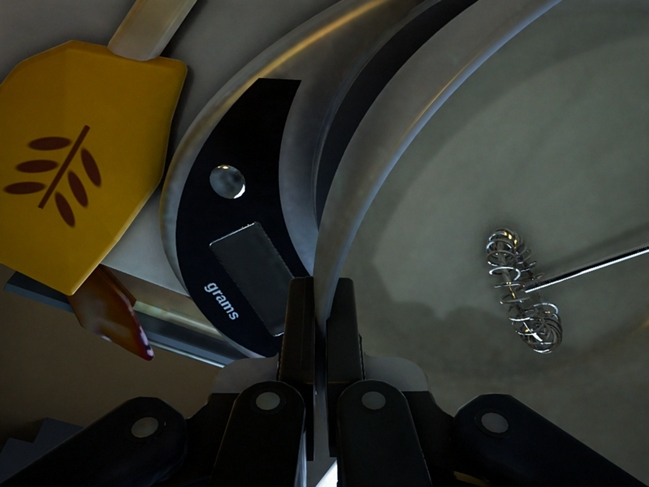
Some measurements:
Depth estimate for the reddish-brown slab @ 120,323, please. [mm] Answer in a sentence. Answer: In this image, the depth of the reddish-brown slab @ 120,323 is roughly 812 mm.
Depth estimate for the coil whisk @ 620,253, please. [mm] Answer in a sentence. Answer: In this image, the depth of the coil whisk @ 620,253 is roughly 145 mm.
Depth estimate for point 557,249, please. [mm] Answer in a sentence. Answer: In this image, the depth of point 557,249 is roughly 180 mm.
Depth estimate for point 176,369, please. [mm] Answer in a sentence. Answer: In this image, the depth of point 176,369 is roughly 1369 mm.
